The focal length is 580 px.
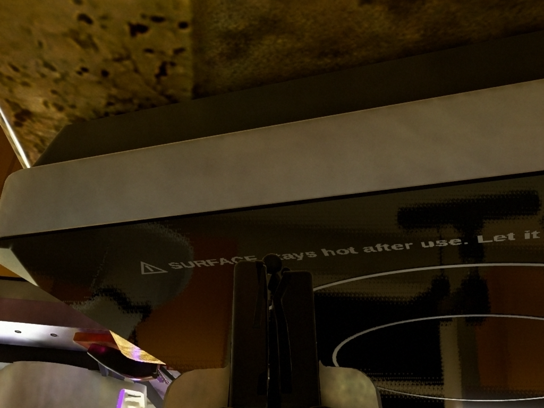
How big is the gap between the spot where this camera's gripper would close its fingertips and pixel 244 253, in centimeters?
3.9

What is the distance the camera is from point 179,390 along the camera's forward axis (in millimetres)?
109

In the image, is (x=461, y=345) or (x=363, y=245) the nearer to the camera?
(x=363, y=245)

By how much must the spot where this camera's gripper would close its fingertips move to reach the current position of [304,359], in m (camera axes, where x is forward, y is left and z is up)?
(-0.027, -0.007, -0.007)

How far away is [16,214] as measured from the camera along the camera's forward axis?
0.186 metres

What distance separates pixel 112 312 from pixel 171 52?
10.6 cm

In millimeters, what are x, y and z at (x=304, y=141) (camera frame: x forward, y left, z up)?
(157, -9, 17)

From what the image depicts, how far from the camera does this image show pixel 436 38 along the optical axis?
0.584 feet

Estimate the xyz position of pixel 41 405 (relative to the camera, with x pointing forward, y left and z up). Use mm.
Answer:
(607, 242, -211)

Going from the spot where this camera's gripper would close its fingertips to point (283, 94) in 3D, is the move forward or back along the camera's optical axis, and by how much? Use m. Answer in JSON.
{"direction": "forward", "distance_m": 0.044}

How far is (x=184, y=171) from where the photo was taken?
16.8 centimetres

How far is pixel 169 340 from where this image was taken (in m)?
0.257

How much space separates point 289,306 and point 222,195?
47 mm

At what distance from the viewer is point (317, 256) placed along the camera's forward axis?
17.4 cm

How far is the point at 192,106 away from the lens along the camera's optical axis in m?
0.197

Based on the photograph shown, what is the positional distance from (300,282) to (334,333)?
0.358 ft

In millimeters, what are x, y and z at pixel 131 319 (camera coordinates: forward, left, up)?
(237, 58, -47)

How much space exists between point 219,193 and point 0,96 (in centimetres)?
11.5

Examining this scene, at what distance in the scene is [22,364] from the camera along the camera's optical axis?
0.627m

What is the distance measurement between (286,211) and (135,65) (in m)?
0.085

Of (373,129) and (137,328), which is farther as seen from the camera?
(137,328)

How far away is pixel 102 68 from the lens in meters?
0.203

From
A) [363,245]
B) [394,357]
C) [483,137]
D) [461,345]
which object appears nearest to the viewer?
[483,137]

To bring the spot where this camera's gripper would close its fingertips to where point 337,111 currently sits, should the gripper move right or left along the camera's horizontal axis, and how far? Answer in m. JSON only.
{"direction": "right", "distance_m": 0.019}

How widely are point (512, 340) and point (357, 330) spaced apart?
0.058m

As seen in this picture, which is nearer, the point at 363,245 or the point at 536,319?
the point at 363,245

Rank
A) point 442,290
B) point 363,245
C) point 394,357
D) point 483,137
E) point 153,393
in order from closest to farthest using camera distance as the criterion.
point 483,137, point 363,245, point 442,290, point 394,357, point 153,393
